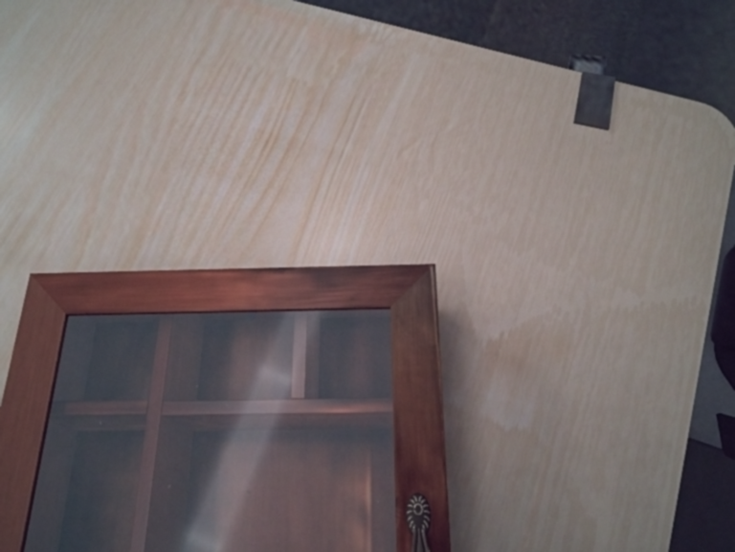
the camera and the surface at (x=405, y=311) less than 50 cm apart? Yep.
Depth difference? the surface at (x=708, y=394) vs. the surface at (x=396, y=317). About 41.6 cm.
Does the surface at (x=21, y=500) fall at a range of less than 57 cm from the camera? Yep.
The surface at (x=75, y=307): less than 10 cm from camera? Nope.
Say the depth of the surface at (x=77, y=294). About 28.6 cm.
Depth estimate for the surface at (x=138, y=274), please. About 28.8 cm.
